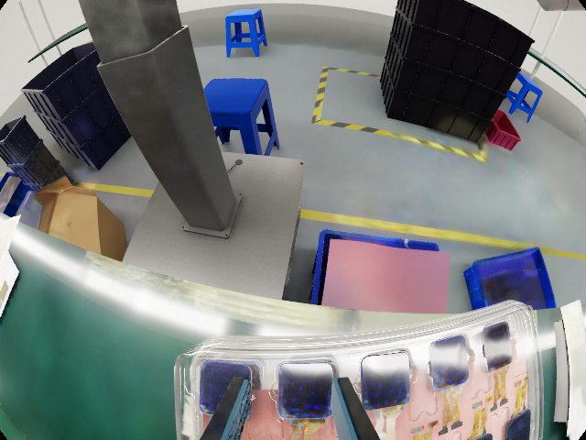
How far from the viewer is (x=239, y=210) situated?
0.817m

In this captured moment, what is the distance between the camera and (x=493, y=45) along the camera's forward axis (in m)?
0.842

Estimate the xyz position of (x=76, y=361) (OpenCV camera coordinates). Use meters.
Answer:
(-0.250, 0.163, 0.174)

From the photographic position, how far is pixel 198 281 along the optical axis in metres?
0.692

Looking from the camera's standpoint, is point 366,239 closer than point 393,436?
No

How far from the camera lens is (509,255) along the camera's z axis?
2.945 feet

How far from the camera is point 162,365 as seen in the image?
18.8cm

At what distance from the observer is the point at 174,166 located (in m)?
0.505

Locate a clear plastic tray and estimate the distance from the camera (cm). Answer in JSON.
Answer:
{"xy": [338, 337], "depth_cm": 15.7}

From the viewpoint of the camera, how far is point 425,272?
630 mm

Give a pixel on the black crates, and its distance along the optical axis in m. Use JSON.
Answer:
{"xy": [470, 69], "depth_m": 1.037}

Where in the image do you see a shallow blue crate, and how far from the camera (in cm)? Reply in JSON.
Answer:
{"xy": [548, 291], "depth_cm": 80.5}

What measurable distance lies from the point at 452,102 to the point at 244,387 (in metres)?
1.812

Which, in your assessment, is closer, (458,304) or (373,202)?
(458,304)

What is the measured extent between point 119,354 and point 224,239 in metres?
0.581

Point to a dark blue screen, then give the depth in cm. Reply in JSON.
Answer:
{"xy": [526, 378], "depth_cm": 11.2}

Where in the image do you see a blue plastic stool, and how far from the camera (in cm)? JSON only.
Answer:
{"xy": [237, 99], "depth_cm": 87.8}

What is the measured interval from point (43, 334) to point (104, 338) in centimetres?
12.5

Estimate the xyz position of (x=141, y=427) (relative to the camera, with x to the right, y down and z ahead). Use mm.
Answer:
(-150, 205, 151)

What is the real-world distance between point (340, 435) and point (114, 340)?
24.2 centimetres

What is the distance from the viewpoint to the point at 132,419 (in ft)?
0.504

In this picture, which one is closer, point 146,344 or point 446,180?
point 146,344
